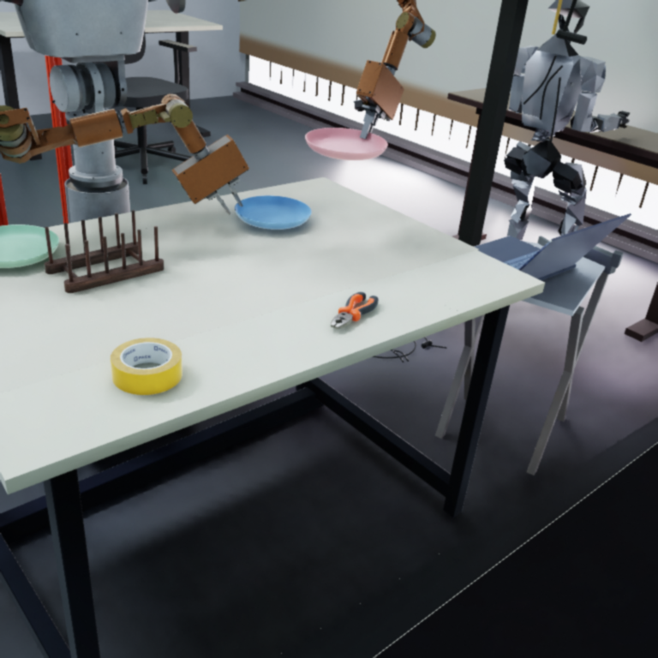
* **the yellow tape roll seen at [145, 381] depth:** 1.13 meters
* **the point at [360, 529] distance to camera:** 1.95 meters
* **true distance the yellow tape roll seen at [145, 381] to the pink plate seen at [350, 141]:** 0.89 meters
* **depth to the wooden dish rack seen at [54, 267]:** 1.47 meters
* **depth of the blue plate seen at [253, 212]:** 1.84 meters
* **the blue plate seen at [253, 212]–the point at [338, 152] distance:** 0.34 meters
* **which farther the point at [145, 488] vs the pink plate seen at [350, 141]:** the point at [145, 488]
* **the laptop seen at [565, 248] distance from the wooden dish rack seen at [54, 267]:** 1.24 meters
